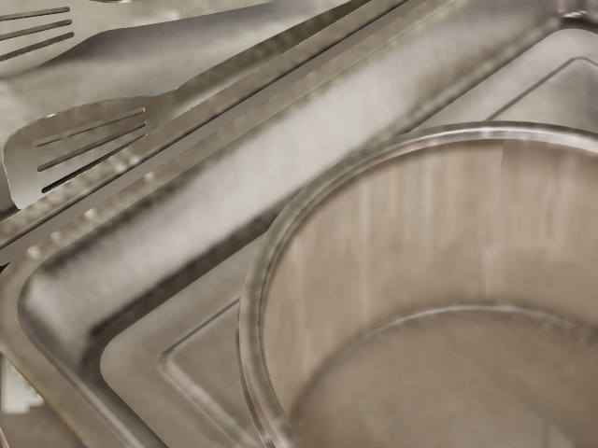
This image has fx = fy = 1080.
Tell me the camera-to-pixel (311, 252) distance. I'd say 37.4 centimeters.
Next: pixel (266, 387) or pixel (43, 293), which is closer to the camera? Closer: pixel (266, 387)
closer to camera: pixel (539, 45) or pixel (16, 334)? pixel (16, 334)
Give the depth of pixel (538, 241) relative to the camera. About 41.3 centimeters from the camera.
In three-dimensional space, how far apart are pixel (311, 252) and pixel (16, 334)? They're about 11.9 centimeters apart.
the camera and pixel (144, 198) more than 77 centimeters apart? no
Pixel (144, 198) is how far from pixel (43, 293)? Straight line: 5.8 centimeters.
